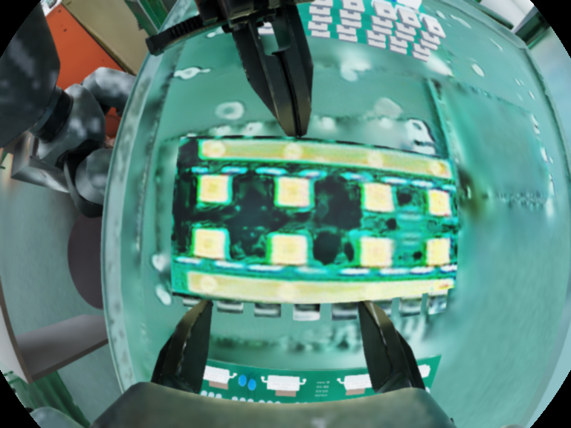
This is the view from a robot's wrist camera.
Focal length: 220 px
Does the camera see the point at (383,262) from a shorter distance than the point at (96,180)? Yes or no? Yes
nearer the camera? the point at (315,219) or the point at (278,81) The point at (278,81)
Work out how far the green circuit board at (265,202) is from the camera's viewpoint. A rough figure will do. Roughly 12 centimetres
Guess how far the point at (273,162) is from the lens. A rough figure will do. Roughly 12 centimetres
